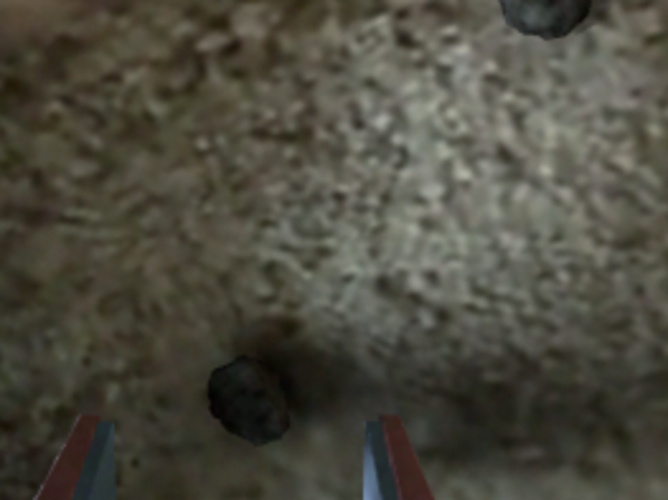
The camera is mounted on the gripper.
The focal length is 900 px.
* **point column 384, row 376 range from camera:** 211 millimetres
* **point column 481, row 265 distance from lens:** 203 millimetres
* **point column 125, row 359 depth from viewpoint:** 216 millimetres
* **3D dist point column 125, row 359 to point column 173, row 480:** 33 millimetres
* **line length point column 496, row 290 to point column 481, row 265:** 6 millimetres
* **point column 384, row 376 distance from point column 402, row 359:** 6 millimetres
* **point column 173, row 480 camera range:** 226 millimetres
